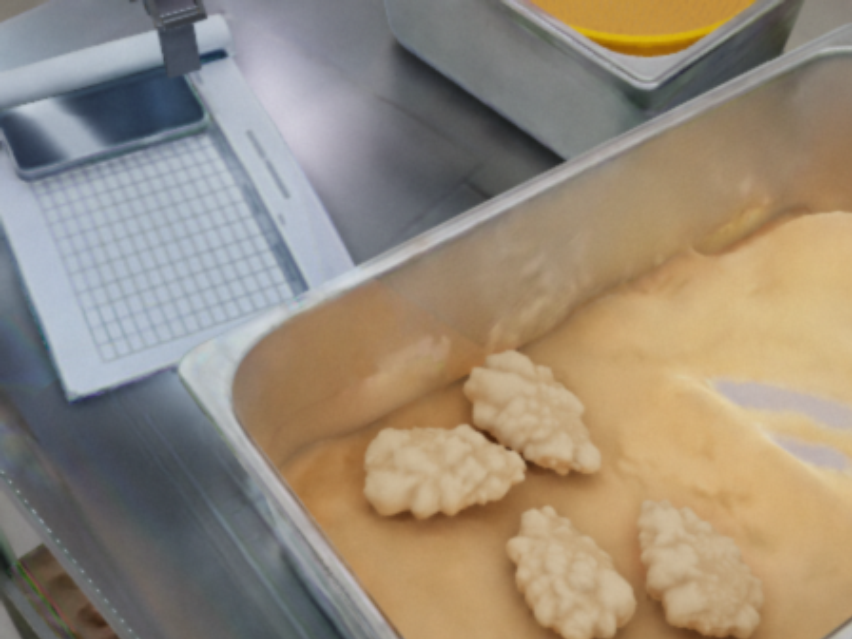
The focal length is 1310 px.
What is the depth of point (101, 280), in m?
0.896
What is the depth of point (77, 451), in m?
0.820
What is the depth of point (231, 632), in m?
0.748
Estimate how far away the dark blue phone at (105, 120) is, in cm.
94.8
